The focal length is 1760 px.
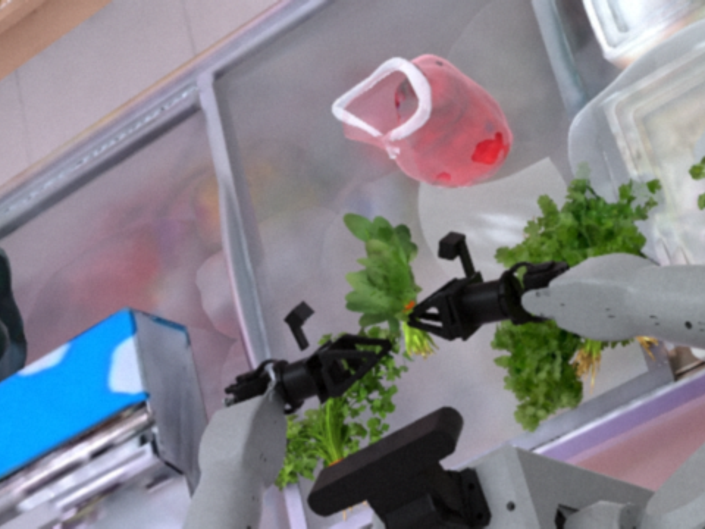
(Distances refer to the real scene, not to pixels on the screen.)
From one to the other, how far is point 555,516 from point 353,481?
0.215 m

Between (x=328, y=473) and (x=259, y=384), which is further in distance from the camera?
(x=259, y=384)

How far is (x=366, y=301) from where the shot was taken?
2.419m

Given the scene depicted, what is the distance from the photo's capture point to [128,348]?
2.927 meters

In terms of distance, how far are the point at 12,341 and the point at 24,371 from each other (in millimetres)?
227

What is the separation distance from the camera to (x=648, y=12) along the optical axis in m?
2.658

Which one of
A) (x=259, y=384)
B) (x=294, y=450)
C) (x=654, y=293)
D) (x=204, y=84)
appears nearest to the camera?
(x=654, y=293)

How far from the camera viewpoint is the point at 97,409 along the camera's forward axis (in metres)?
2.932

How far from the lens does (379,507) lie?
1730mm

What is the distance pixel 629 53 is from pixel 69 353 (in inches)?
42.39

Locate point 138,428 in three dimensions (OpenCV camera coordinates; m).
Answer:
(-0.348, 0.267, 2.872)

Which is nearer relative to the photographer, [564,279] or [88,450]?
[564,279]

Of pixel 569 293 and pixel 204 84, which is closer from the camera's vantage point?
pixel 569 293

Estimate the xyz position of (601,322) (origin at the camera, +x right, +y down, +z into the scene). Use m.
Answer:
(0.319, 0.074, 2.255)

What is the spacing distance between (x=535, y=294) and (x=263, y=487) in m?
0.475

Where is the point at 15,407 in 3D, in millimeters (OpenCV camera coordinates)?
(-583, 248, 3053)

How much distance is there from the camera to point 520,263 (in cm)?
238.3

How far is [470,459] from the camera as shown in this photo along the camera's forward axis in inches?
104.32

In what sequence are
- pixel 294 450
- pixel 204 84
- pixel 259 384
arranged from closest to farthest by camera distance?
pixel 259 384 < pixel 294 450 < pixel 204 84

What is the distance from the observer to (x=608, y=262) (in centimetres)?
228.1

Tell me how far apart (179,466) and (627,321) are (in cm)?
93.8

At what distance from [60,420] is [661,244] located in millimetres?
1084

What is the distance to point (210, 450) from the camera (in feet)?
8.141
